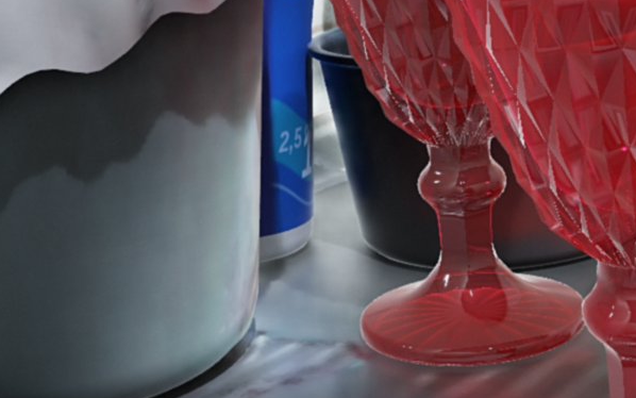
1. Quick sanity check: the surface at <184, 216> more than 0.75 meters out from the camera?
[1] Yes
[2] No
2
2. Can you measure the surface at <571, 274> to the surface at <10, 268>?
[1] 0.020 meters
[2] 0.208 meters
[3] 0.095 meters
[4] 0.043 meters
2
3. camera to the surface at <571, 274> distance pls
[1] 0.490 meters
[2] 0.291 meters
1
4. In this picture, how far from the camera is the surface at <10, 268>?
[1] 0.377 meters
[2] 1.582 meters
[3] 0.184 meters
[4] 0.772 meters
1
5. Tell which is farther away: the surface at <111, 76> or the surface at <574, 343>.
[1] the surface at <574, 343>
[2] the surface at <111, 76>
1
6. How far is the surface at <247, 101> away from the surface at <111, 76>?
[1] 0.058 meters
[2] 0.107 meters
1
